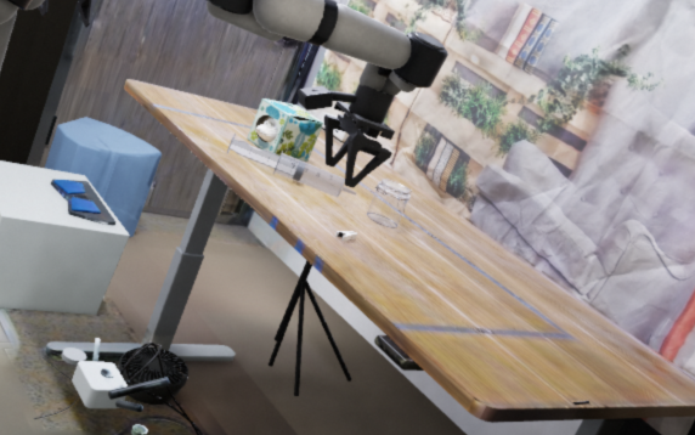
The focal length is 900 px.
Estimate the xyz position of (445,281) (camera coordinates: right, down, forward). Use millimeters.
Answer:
(197, 129, 1832)

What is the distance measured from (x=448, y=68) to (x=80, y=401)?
137.5 centimetres

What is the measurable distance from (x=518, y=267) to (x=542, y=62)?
0.520 m

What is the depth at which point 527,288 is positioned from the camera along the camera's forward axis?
6.625 feet

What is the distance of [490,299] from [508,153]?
569mm

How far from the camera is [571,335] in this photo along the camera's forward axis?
182.3cm

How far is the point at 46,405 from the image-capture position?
2.414 metres

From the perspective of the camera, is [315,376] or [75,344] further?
[315,376]

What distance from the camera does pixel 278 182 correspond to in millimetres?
2029

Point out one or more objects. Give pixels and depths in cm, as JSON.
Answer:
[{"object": "clear jar", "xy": [388, 208], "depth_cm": 202.4}, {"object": "clear syringe", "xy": [320, 182], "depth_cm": 207.5}]

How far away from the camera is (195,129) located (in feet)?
7.156

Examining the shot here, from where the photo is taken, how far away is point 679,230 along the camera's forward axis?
6.385ft

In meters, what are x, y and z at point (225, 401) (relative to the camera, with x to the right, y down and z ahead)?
(-0.380, 0.572, 2.802)

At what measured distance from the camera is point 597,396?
1561 millimetres

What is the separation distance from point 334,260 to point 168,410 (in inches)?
46.26

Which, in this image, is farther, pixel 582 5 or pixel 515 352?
pixel 582 5

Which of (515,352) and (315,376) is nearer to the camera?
(515,352)

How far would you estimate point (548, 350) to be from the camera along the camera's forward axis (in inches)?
66.34
